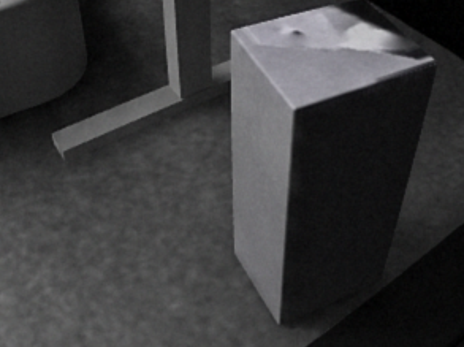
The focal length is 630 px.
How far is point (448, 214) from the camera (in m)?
1.175
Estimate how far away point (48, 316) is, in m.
0.925
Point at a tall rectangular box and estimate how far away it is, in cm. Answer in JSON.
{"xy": [346, 127], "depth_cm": 73.5}
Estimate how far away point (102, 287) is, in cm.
98.2
